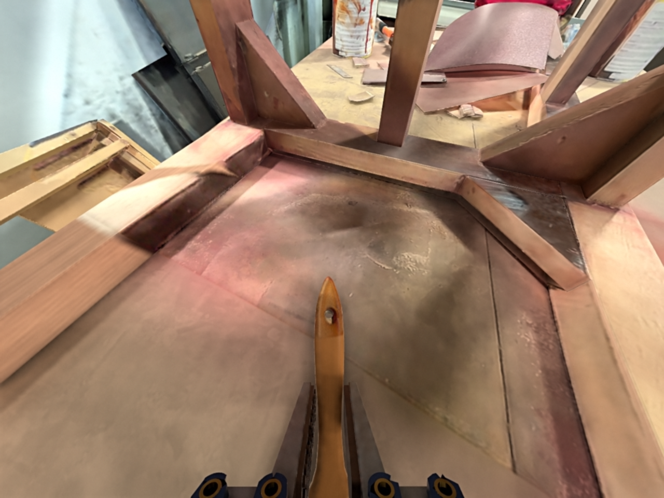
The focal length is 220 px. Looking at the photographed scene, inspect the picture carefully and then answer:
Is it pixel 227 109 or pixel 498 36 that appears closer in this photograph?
pixel 227 109

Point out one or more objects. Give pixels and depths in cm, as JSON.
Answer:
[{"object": "orange handled paint brush", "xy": [331, 387], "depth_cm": 13.1}, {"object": "folded scraps", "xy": [462, 111], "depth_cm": 38.3}, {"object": "curved mauve sandpaper sheet", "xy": [526, 34], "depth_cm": 45.2}, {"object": "mauve rectangular slab", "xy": [368, 74], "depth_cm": 50.4}]

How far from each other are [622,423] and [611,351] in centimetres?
3.7

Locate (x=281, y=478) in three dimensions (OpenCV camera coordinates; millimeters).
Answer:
(-16, 73, 70)

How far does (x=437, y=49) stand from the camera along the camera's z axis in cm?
50.4

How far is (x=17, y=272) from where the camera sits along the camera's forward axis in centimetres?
15.9

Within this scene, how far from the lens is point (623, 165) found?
180mm

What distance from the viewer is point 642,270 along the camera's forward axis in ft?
0.527

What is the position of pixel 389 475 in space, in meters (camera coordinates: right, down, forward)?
(0.018, 0.073, 0.071)

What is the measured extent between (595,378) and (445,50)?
2.061ft

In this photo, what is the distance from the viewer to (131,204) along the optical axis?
202 mm

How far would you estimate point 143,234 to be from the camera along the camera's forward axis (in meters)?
0.200

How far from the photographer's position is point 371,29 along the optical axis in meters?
0.578

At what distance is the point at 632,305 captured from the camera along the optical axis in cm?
14.5

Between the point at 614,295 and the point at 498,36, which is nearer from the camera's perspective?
the point at 614,295

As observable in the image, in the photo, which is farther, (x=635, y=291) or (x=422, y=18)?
(x=422, y=18)

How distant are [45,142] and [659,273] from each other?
1058 mm

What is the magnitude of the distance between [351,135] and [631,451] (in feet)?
1.062
